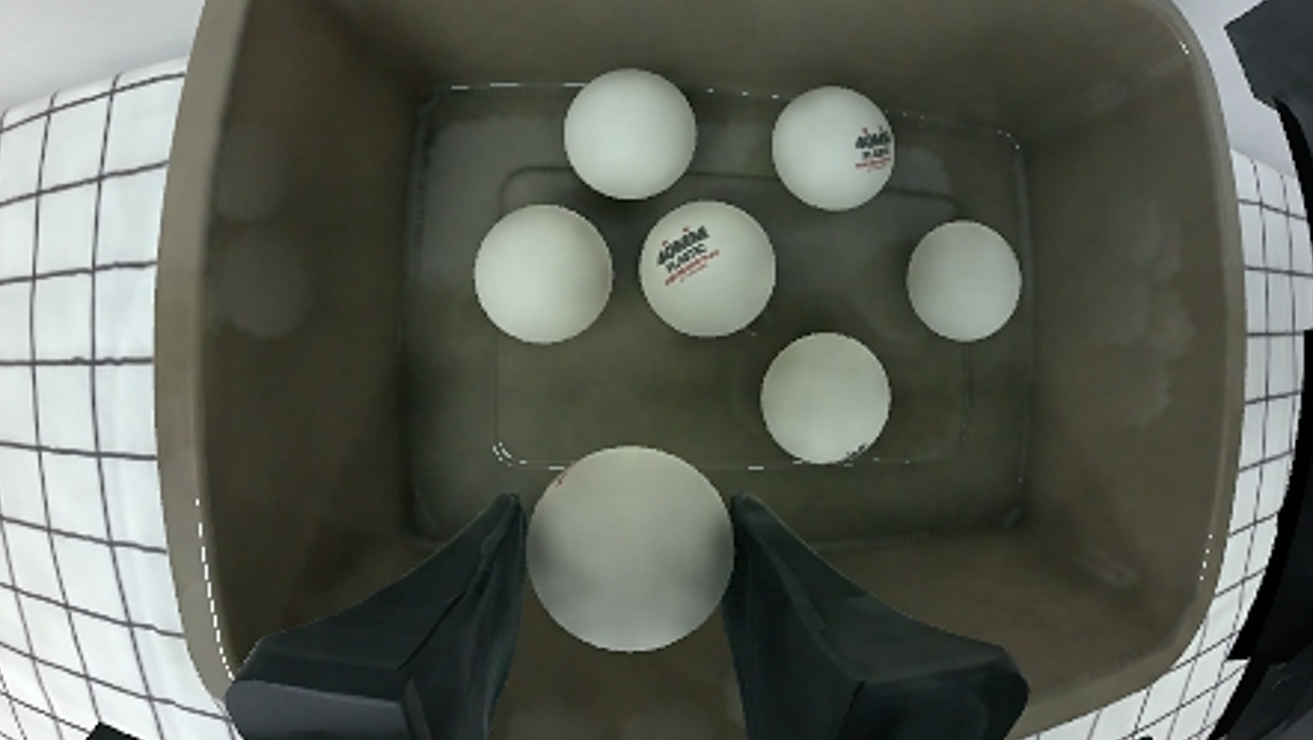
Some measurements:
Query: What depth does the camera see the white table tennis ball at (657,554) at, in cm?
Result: 9.5 cm.
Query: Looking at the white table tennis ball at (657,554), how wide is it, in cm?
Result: It's about 3.7 cm across.
